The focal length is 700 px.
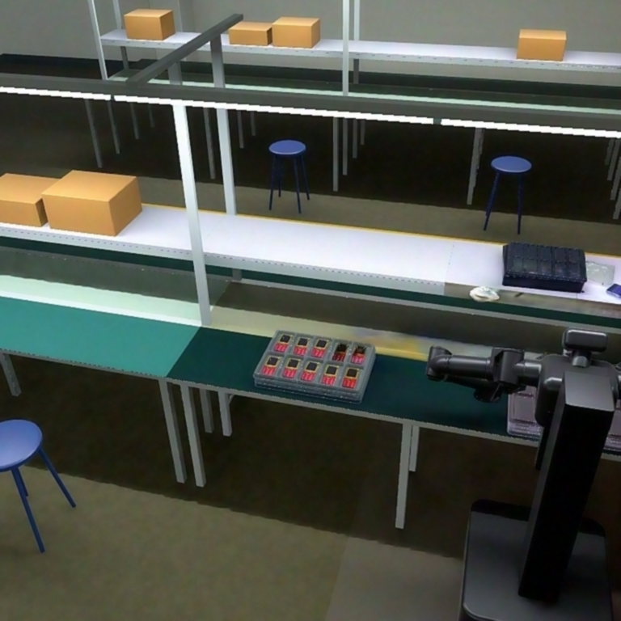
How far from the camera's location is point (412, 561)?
3.312 meters

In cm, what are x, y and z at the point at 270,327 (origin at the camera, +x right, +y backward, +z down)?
(-20.4, -358.6, 8.4)

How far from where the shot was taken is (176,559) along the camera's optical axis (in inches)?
131.88

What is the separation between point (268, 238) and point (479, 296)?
108.5cm

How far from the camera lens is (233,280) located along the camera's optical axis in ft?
12.984

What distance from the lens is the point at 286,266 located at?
3.325 m

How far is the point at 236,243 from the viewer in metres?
3.466

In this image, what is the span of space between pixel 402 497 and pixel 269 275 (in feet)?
4.717

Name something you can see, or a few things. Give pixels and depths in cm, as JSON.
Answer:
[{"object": "filled tray", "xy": [280, 370], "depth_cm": 318.7}, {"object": "black tray", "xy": [548, 267], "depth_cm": 306.1}]

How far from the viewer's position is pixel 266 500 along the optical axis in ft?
11.917

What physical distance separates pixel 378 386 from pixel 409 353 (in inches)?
11.27

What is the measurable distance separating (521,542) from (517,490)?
664 mm

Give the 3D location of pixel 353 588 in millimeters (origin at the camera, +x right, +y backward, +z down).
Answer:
(197, -3202, 1263)

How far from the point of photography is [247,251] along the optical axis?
3.404 meters

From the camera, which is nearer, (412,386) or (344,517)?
(412,386)

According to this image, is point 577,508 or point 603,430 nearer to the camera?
point 603,430

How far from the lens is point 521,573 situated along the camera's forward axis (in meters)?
2.792

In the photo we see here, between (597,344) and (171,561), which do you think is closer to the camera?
(597,344)
